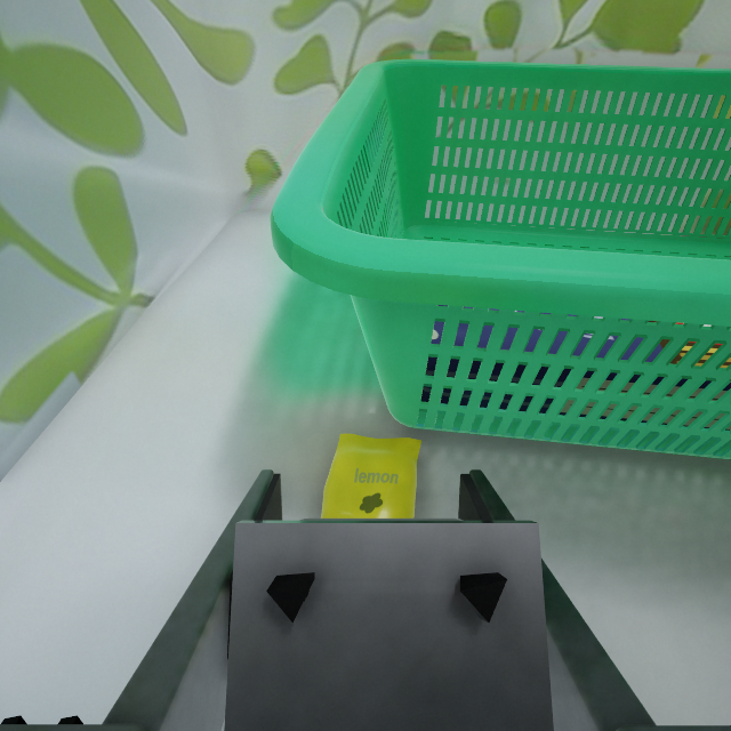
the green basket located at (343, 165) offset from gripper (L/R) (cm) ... 1 left
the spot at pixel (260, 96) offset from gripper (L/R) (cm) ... 7 left
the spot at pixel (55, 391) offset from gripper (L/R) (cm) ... 15 left
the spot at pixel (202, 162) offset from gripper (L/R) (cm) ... 11 left
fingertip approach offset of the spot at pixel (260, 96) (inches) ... 8
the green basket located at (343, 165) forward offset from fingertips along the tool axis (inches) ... 2
